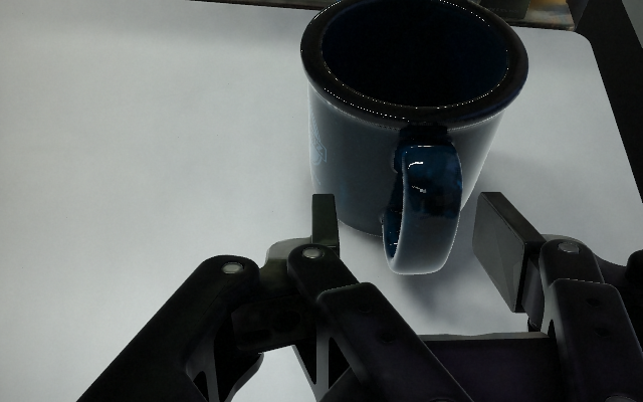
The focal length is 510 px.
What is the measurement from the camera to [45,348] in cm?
24.2

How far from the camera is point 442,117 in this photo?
0.208 meters

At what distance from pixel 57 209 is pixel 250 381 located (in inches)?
6.05

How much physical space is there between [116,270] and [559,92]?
1.026 ft

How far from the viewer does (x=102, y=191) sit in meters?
0.302

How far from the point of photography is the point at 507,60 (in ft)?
0.763

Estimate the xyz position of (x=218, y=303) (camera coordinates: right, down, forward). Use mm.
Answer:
(-21, 21, 104)

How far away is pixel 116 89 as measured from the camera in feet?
1.176

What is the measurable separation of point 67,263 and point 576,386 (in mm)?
260

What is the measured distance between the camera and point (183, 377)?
0.084 metres

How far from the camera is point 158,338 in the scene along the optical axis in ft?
0.304

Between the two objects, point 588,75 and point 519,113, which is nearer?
point 519,113

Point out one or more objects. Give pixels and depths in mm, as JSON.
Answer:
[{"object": "dark blue mug", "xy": [396, 75], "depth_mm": 303}]

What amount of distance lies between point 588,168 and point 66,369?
31.1cm

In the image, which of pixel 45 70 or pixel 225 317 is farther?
pixel 45 70

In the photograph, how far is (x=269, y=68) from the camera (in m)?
0.375

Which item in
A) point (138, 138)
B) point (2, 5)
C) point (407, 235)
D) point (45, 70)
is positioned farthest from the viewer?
point (2, 5)

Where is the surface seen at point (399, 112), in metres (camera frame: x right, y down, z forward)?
(0.032, -0.036, 0.209)
